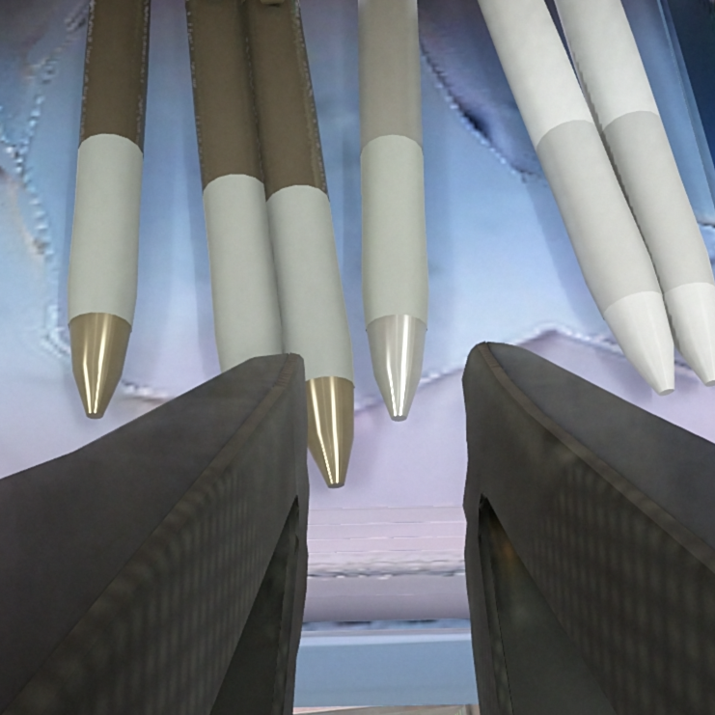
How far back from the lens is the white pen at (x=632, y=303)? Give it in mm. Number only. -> 128
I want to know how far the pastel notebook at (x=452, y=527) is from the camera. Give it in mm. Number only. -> 131
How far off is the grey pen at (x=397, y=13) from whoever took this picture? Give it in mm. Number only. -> 156
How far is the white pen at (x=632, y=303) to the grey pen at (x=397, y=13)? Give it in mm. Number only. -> 72
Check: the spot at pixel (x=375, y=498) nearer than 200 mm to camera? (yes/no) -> yes
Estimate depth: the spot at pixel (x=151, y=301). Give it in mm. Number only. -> 138
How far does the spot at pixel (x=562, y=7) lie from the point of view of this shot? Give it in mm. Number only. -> 163
